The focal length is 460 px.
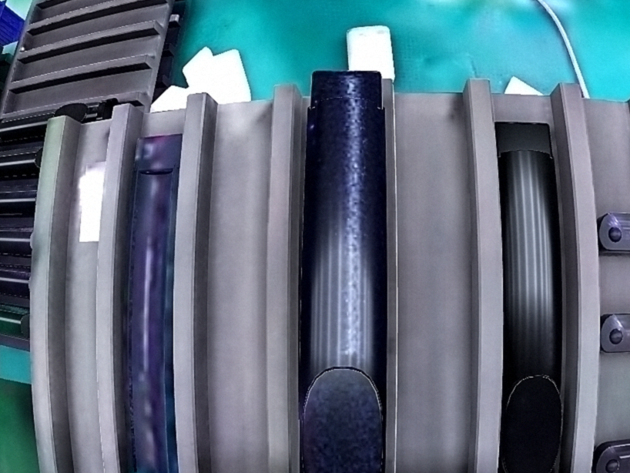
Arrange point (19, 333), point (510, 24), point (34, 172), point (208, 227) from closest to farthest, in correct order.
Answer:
point (208, 227) → point (19, 333) → point (34, 172) → point (510, 24)

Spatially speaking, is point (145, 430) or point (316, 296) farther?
point (145, 430)

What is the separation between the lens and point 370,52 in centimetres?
34.8

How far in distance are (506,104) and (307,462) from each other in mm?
130

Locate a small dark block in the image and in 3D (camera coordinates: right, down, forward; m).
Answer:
[613,225], at (0.097, -0.005, 0.130)

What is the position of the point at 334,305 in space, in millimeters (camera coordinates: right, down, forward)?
(5, 17, 112)

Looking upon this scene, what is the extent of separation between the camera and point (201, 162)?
0.15m

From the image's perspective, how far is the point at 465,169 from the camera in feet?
0.48

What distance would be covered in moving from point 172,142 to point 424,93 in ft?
0.30

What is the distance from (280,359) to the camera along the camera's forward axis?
13.9cm

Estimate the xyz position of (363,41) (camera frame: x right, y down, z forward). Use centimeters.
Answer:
(3.8, -15.8, 35.1)

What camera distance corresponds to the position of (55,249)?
0.537ft

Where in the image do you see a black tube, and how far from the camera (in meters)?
(347, 196), 0.118 meters

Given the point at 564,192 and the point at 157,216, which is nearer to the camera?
the point at 564,192

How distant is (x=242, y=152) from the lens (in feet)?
0.53

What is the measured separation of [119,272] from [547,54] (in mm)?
367

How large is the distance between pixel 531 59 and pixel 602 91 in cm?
6.9

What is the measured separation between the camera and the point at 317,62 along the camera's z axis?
0.37 metres

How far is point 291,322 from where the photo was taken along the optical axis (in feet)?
0.47
